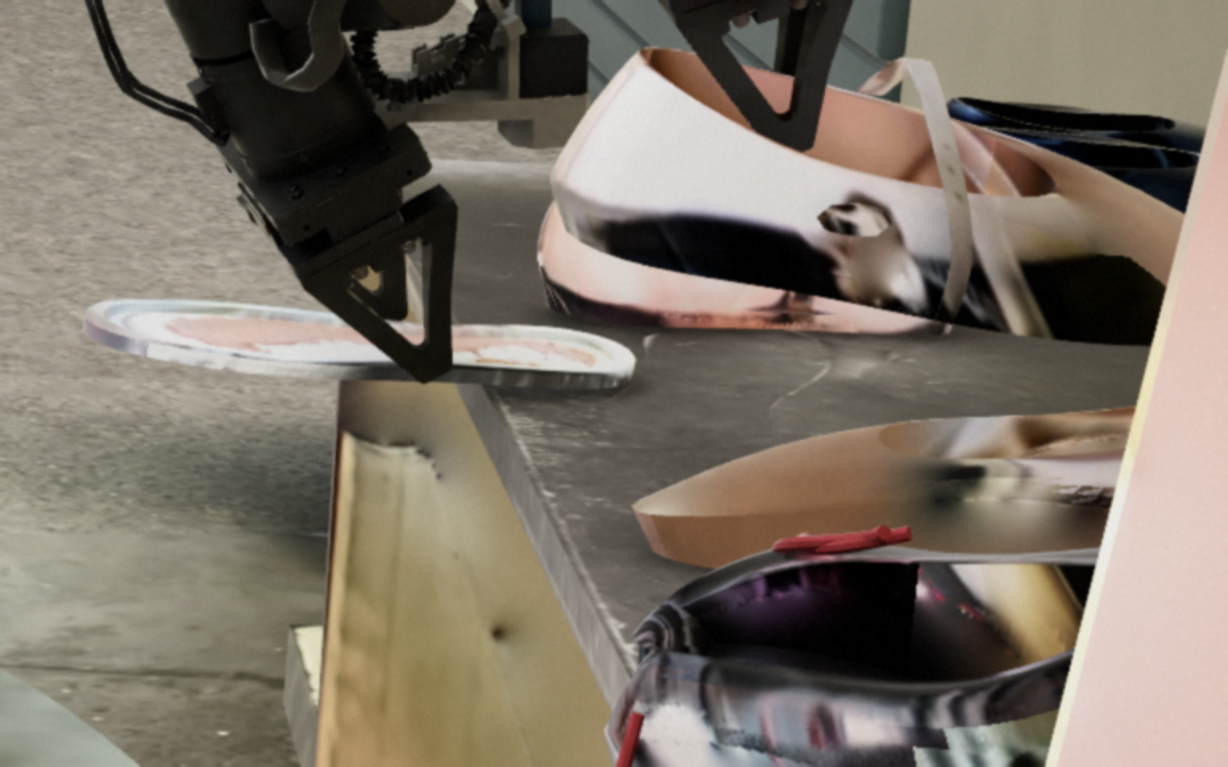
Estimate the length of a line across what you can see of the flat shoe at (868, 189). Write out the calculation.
Physical span ≈ 8.9 cm
Edges: (847, 301), (893, 60)
Span in pixels = √((893 - 847)² + (301 - 60)²) = 245 px
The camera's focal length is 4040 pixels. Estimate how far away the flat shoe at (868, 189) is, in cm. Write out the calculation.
Distance from the camera = focal length · physical span / span in pixels = 4040 · 8.9 / 245 = 146.8 cm
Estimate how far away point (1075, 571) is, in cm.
113.5
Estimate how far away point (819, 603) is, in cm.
119.3
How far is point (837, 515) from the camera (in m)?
1.395
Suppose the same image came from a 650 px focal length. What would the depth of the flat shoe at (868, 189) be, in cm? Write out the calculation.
Distance from the camera = focal length · physical span / span in pixels = 650 · 8.9 / 245 = 23.6 cm
